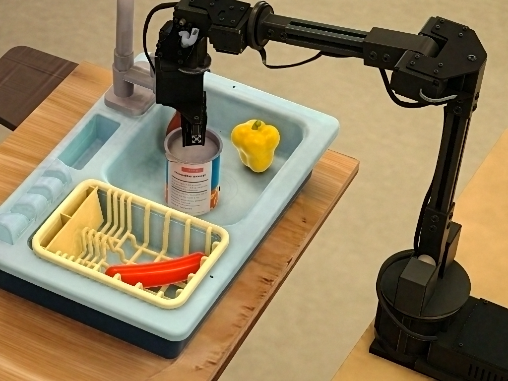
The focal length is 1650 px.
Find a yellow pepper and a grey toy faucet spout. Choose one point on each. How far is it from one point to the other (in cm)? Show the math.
Yellow pepper: at (260, 150), depth ≈ 190.7 cm
Grey toy faucet spout: at (124, 34), depth ≈ 187.4 cm
Gap in the image plane ≈ 20.2 cm
Depth gap = 190.7 - 187.4 = 3.3 cm
Straight-line distance = √(gap in the image plane² + depth gap²) = √(20.2² + 3.3²) = 20.5 cm
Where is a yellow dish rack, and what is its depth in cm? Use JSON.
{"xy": [62, 229], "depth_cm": 176.9}
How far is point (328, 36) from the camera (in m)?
1.62
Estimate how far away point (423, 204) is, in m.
1.71
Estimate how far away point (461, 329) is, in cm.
178.1
